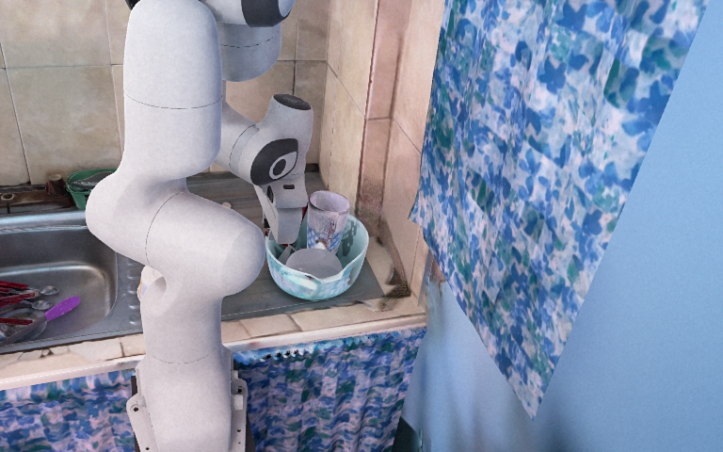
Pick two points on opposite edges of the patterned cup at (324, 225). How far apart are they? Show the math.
Real size ~ 12.3 cm
Endpoints: (319, 248), (332, 191)
Apparent size = sqrt((332 - 319)**2 + (248 - 191)**2) = 58 px
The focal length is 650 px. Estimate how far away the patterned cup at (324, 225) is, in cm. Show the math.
Depth = focal length * real size / apparent size = 650 * 12.3 / 58 = 137.8 cm
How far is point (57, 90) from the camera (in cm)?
136.8
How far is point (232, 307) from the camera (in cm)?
126.4
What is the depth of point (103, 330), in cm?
119.0
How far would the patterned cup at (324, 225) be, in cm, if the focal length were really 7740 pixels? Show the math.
Depth = focal length * real size / apparent size = 7740 * 12.3 / 58 = 1641.4 cm
